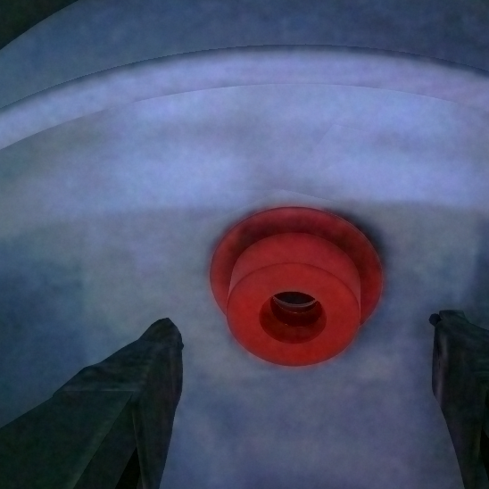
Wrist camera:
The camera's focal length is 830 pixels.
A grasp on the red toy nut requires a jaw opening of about 3.1 centimetres.
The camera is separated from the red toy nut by 15.0 centimetres.
